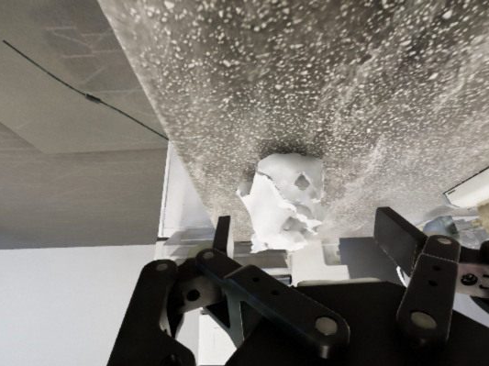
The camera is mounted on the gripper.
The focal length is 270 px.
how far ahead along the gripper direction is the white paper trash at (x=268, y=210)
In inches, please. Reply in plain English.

The approach-axis offset between the TCP and the white paper trash is 3.2 inches.

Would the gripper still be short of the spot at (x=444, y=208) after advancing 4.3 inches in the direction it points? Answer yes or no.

yes

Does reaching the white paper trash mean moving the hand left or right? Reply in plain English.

Relative to my fingers, the white paper trash is on my left.

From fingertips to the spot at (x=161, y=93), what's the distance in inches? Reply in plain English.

The gap between the jaw tips and the spot at (x=161, y=93) is about 5.0 inches.

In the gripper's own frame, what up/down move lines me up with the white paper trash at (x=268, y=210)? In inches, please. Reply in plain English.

For the arm to point straight at the white paper trash at (x=268, y=210), its up/down shift in the gripper's frame is 1.3 inches down.

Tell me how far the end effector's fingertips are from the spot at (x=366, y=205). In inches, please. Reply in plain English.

The separation between the fingertips and the spot at (x=366, y=205) measures 11.8 inches.

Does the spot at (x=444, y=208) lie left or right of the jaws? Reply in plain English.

With respect to the fingers, the spot at (x=444, y=208) is located on the right.

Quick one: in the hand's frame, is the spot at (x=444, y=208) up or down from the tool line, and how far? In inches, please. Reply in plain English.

The TCP, moving up or down in the gripper's own frame to center on the spot at (x=444, y=208), needs to go 4.4 inches down.

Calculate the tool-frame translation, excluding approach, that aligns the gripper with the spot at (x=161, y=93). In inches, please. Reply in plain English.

To line the gripper up with the spot at (x=161, y=93) in its own frame, it should move 3.6 inches left and 2.9 inches up.

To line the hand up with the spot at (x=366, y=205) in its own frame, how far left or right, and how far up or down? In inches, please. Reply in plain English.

The sideways and vertical offset from the gripper's axis to the spot at (x=366, y=205) is 6.4 inches right and 3.8 inches down.

